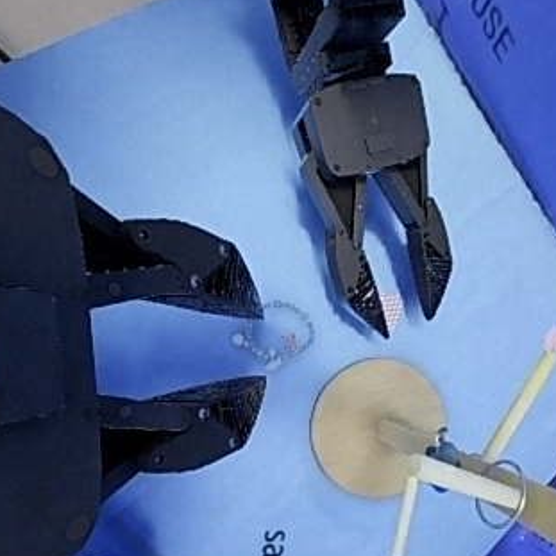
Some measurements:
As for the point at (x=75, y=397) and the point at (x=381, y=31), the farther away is the point at (x=381, y=31).
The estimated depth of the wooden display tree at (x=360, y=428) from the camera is 302 mm.
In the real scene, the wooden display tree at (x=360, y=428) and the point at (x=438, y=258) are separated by 171 mm, point to point.
